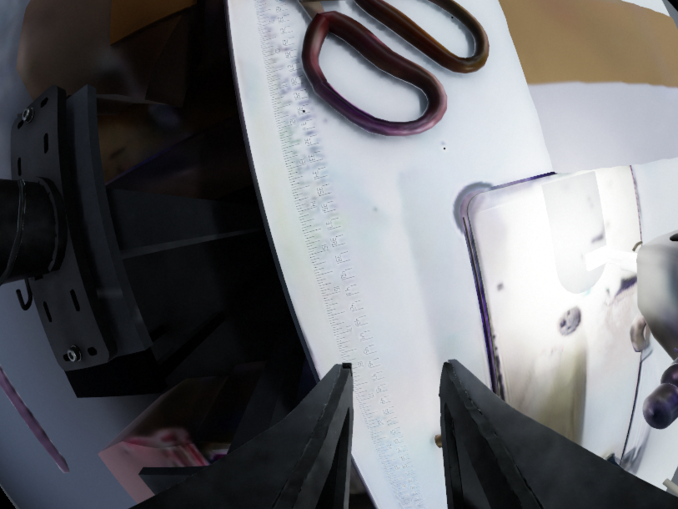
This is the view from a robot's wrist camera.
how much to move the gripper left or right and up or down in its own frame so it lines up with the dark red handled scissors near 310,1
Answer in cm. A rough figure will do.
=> left by 5 cm, then up by 16 cm
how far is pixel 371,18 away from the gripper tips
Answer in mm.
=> 208 mm
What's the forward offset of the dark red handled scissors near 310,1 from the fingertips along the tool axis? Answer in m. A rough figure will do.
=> 0.13 m
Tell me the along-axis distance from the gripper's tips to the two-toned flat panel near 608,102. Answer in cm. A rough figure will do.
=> 16 cm
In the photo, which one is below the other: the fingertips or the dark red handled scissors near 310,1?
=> the fingertips
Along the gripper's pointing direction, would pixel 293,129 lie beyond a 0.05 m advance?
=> yes
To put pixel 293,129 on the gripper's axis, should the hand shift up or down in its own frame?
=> up
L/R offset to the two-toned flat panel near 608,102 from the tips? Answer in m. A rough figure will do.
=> right by 0.19 m
